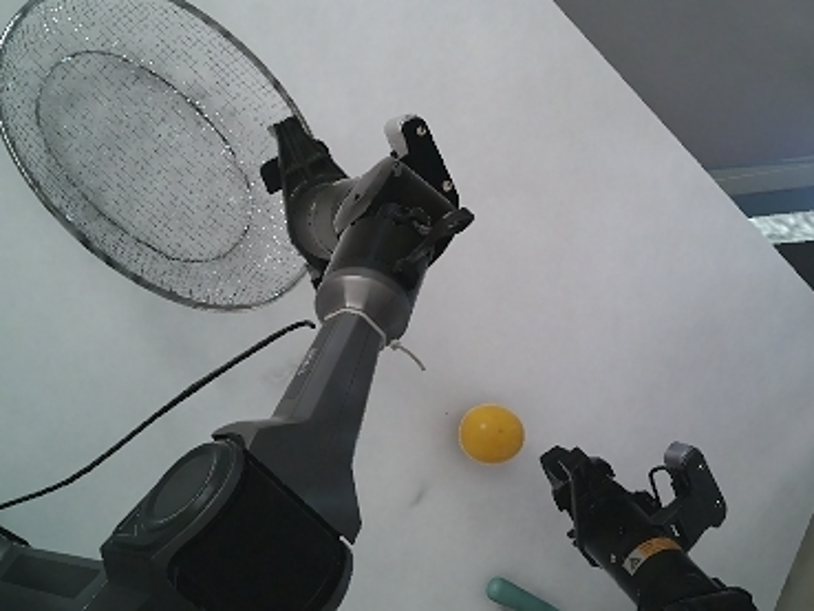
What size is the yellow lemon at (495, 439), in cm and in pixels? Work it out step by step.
Real size ≈ 6.1 cm
Endpoints: (468, 412), (513, 457)
Size in the image = √((513 - 468)² + (457 - 412)²) = 64 px
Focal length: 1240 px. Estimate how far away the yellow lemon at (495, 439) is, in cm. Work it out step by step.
Distance = focal length × real size / size in the image = 1240 × 6.1 / 64 = 118.2 cm
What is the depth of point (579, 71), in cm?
134.9
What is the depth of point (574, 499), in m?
1.011
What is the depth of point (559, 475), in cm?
107.1
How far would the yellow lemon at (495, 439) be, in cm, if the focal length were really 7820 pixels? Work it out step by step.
Distance = focal length × real size / size in the image = 7820 × 6.1 / 64 = 745.3 cm
